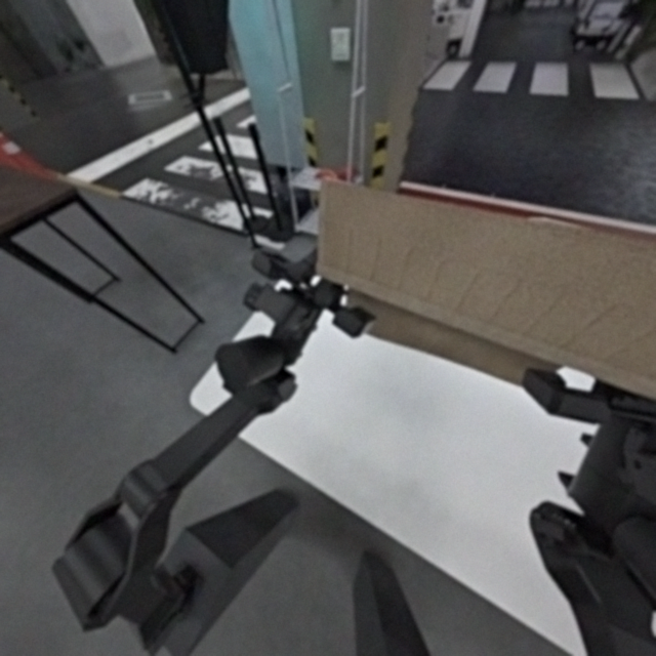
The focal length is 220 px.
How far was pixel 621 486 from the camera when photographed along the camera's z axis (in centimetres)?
20.4

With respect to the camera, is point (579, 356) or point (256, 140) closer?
point (579, 356)

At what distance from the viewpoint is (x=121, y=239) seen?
1117 mm

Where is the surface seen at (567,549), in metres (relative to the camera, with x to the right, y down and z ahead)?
(0.236, 0.219, 0.219)

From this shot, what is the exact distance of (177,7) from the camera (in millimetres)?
1073

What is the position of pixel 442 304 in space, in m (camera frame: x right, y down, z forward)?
(0.111, -0.022, 0.215)

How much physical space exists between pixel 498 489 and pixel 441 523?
0.152m

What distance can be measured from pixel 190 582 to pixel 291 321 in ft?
1.909

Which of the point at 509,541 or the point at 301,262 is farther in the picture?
the point at 509,541

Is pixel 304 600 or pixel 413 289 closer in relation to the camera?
pixel 413 289

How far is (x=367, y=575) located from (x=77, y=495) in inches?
62.20

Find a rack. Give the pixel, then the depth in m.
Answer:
[315, 181], 1.889 m

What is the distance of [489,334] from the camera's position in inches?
8.27

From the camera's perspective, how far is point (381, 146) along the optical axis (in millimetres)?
1699

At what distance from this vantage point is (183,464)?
24.4 centimetres

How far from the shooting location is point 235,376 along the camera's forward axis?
25.9 cm

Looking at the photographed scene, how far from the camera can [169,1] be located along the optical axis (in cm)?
106.9

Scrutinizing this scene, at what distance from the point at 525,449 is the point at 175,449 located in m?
0.718
